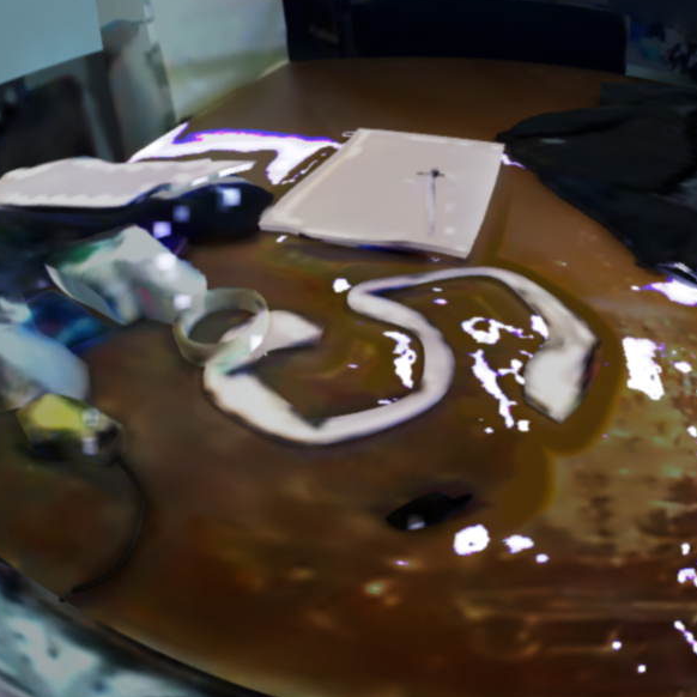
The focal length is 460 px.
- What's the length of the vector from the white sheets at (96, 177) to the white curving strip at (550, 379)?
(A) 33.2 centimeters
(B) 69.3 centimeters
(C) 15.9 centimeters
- (B)
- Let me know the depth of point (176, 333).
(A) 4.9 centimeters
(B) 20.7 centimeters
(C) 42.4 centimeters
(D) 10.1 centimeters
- (C)
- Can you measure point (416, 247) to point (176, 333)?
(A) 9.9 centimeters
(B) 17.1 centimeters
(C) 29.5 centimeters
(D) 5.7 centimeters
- (C)
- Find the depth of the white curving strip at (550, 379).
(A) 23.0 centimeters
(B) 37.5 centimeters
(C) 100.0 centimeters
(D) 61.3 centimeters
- (B)
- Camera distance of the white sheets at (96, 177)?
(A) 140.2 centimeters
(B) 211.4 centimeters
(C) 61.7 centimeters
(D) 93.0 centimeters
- (C)
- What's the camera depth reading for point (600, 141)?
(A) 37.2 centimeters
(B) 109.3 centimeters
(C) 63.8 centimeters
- (C)
